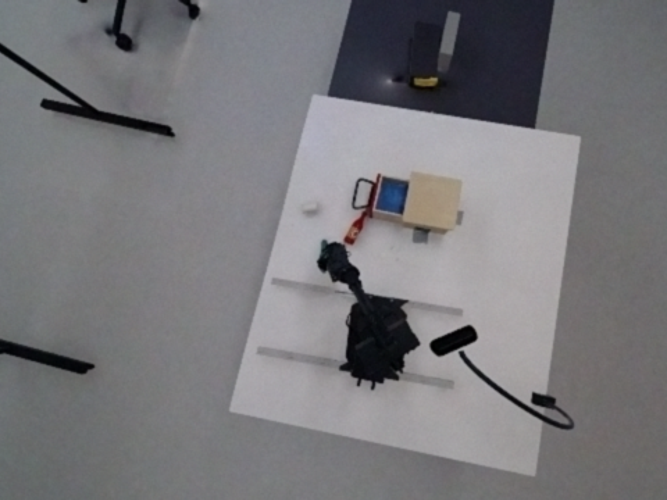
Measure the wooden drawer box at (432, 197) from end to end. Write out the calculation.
Real size ≈ 16.0 cm
Opposite edges: (427, 228), (436, 175)
Size in the image = √((436 - 427)² + (228 - 175)²) = 54 px
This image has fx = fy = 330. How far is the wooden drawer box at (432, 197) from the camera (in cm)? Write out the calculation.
Depth = focal length × real size / size in the image = 330 × 16.0 / 54 = 97.8 cm
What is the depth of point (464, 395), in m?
0.95
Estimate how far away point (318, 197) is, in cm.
105.3
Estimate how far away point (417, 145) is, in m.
1.07
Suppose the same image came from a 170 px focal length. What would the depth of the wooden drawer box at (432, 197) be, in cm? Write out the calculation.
Depth = focal length × real size / size in the image = 170 × 16.0 / 54 = 50.4 cm
